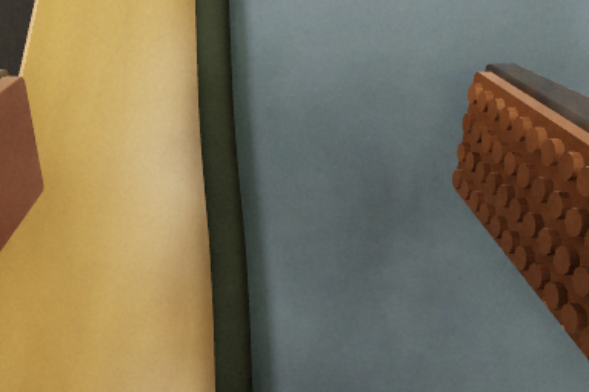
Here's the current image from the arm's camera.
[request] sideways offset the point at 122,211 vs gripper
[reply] 3 centimeters to the left.
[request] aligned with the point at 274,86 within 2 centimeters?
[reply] Yes.
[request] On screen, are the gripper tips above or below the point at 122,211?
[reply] Above.
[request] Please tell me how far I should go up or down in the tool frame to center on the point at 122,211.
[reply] 3 centimeters down.
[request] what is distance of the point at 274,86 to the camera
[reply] 12 centimeters.
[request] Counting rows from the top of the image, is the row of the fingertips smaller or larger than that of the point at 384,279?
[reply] Smaller.
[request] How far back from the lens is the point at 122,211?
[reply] 13 centimeters.
